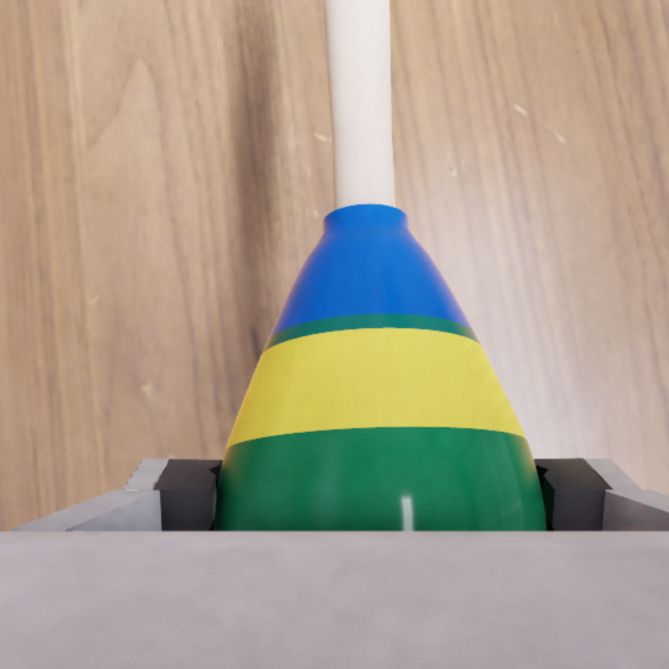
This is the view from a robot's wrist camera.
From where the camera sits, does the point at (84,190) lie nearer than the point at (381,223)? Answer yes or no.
No
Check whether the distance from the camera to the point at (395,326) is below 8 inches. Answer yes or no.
Yes
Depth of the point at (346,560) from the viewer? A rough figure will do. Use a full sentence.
The point at (346,560) is at a depth of 3 inches.
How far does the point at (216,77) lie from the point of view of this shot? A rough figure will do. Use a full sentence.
The point at (216,77) has a depth from the camera of 11 inches.
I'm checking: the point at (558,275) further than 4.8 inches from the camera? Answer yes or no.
Yes
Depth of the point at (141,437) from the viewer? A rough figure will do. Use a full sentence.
The depth of the point at (141,437) is 10 inches.
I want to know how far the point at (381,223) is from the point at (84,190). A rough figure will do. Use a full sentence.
The direct distance between the point at (381,223) and the point at (84,190) works out to 7 inches.
